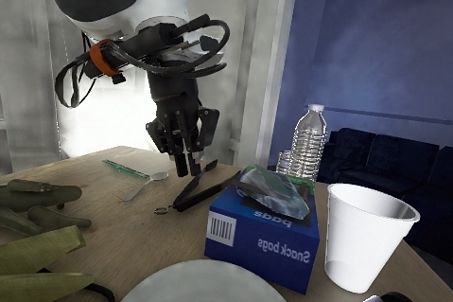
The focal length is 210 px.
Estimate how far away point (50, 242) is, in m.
0.207
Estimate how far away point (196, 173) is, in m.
0.328
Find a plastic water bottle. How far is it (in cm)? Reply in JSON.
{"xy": [315, 142], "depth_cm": 40.7}
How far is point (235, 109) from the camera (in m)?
1.009
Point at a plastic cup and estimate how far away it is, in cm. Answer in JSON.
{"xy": [353, 224], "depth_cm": 21.8}
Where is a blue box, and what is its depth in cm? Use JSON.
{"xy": [243, 224], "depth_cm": 24.1}
